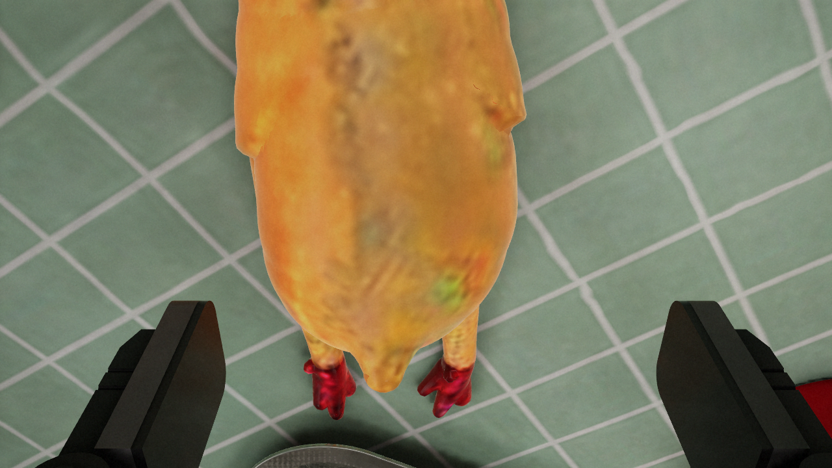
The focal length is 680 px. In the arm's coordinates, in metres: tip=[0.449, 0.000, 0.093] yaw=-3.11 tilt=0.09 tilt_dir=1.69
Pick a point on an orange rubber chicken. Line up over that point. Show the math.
Orange rubber chicken: at (333, 128)
Going straight down, the gripper lands at: (437, 251)
Error right in the image: about -0.022 m
Error up in the image: about 0.028 m
Image right, in the arm's axes = (cos(yaw), sin(yaw)) = (cos(-3.11), sin(-3.11)) = (-1.000, -0.032)
Image up, in the arm's axes = (-sin(yaw), cos(yaw)) = (0.032, -1.000)
Move = error right * image right + error up * image up = -0.022 * (-1.000, -0.032) + 0.028 * (0.032, -1.000) = (0.023, -0.027) m
New position = tip + move = (0.449, 0.000) + (0.023, -0.027) = (0.472, -0.027) m
Distance to move = sqrt(0.023^2 + (-0.027)^2) = 0.035 m
Lined up already (within 0.02 m)? 0.035 >= 0.02, so no
